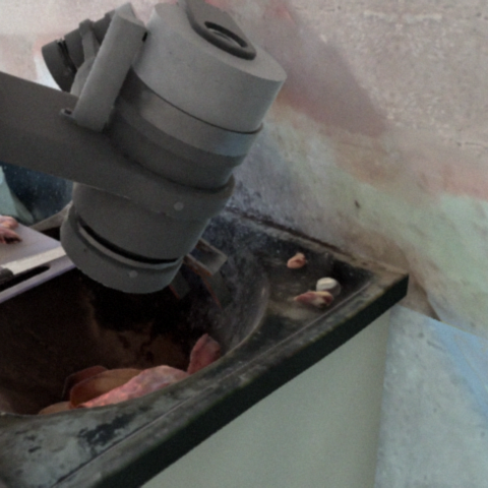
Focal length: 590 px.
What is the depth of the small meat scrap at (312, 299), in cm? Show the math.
Real size ≈ 4.6 cm
Endpoints: (294, 299), (333, 299)
Size in pixels = 333 - 294 = 39 px
Distance = focal length · real size / size in pixels = 590 · 4.6 / 39 = 69.6 cm
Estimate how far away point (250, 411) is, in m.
0.60
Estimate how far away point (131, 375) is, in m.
0.85
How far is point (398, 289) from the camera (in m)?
0.72
